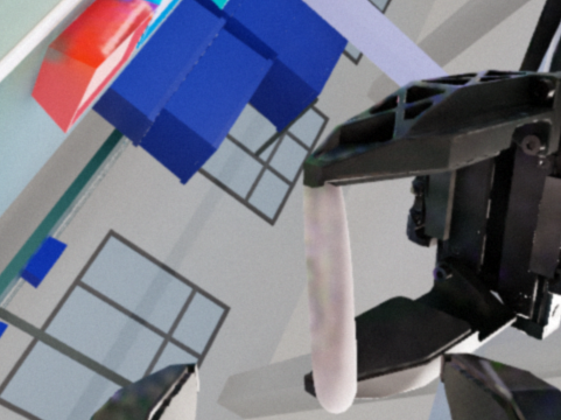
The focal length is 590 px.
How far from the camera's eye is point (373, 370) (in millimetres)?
143

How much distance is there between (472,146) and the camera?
0.132 metres

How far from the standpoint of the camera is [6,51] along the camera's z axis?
60.6 cm

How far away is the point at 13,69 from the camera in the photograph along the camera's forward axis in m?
0.656

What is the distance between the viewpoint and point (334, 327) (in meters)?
0.099

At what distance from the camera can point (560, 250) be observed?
0.530 ft

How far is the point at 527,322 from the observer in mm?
177

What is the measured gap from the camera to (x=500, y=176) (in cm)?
22.1
